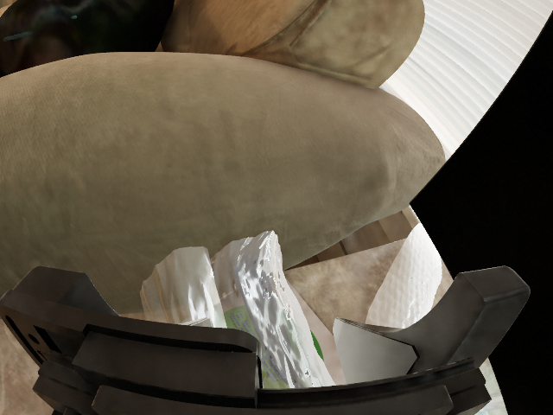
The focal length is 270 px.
From the camera's point of view, is the spot at pixel x=193, y=94 more than 10 inches away?
nope
Depth estimate for the spot at pixel x=179, y=14, please. Roughly is fine. Spell it out.
eighteen inches
Distance of the spot at pixel x=455, y=210 from the lens? Roughly is fine. Spell it out.
eight inches
How far away does the spot at pixel x=251, y=91 sit from the point where this was shot? Roughly is fine. Spell it out.
eight inches
From the camera's point of view, which is nearer: the spot at pixel x=99, y=35 or the spot at pixel x=289, y=115?
the spot at pixel x=289, y=115
Report the depth value at the spot at pixel x=81, y=214. Roughly is fine. Spell it out.
six inches
Measure the straight-line distance from the spot at pixel x=455, y=210 to the spot at pixel x=193, y=94. Roughly is fine. Spell it out.
ten inches
